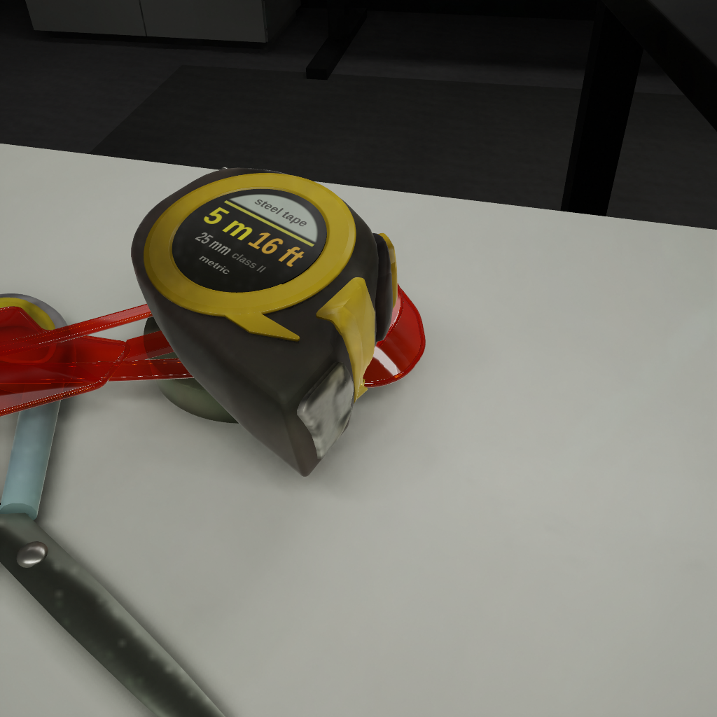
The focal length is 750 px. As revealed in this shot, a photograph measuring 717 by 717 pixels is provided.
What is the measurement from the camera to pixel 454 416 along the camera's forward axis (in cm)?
24.5

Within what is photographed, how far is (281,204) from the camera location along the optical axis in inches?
8.44

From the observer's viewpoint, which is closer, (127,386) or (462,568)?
(462,568)

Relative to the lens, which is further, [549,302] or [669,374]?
[549,302]

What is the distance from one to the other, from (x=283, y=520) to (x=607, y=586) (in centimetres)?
9.0

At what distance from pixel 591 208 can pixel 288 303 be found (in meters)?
1.425

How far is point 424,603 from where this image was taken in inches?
7.66

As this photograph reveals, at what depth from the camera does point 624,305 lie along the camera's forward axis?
0.941 feet

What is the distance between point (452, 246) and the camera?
32.0cm

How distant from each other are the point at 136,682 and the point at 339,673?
4.7 cm

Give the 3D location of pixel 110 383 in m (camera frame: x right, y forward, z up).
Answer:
(-0.086, 0.260, -0.009)

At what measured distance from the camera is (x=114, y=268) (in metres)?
0.313

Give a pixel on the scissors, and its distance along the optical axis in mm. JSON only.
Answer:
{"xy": [73, 601], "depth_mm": 188}

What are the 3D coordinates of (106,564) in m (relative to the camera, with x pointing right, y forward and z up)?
(-0.069, 0.205, -0.056)

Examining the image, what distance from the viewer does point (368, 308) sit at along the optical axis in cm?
20.2

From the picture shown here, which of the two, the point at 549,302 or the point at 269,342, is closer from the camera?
the point at 269,342

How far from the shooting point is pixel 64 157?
0.391 meters

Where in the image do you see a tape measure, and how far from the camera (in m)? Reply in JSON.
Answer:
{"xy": [227, 276], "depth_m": 0.197}

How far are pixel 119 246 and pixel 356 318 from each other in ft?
0.558
